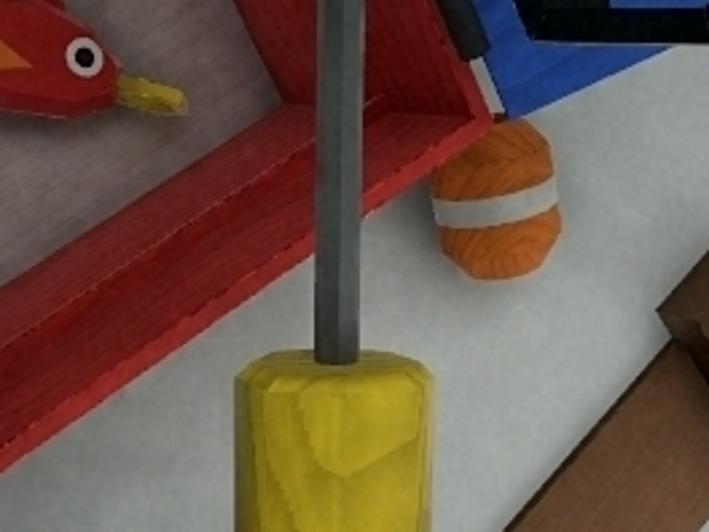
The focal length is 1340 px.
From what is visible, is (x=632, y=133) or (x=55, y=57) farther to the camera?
(x=632, y=133)

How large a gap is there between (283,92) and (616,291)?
0.130 meters

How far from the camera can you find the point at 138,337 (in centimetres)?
24.1

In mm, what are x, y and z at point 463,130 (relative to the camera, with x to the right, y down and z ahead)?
(21, -26, 263)

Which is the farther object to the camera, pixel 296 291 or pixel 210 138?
pixel 296 291

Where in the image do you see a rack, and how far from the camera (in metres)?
[659,484], 0.416 metres

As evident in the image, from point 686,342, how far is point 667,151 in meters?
0.059

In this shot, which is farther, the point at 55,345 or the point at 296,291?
the point at 296,291

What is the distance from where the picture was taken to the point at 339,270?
4.94 inches

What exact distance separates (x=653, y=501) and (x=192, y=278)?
0.217m

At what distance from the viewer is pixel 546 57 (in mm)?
260

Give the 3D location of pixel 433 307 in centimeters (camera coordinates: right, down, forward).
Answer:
(2.2, 1.2, 36.9)

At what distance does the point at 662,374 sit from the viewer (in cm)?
41.0

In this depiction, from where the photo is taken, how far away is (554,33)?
0.123m

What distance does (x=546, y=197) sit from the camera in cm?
34.3

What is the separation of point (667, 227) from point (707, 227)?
1.7 cm

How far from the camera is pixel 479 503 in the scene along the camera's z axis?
0.386 meters

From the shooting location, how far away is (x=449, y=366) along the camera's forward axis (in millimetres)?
374
